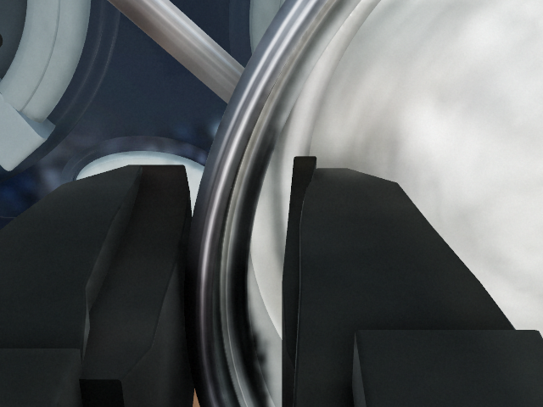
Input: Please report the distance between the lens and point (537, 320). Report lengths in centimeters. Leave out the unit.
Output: 10.8
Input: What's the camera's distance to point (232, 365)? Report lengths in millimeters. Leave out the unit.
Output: 74
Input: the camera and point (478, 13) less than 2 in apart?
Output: No
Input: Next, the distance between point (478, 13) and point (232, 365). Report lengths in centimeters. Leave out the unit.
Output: 4.9
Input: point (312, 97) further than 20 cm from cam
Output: No
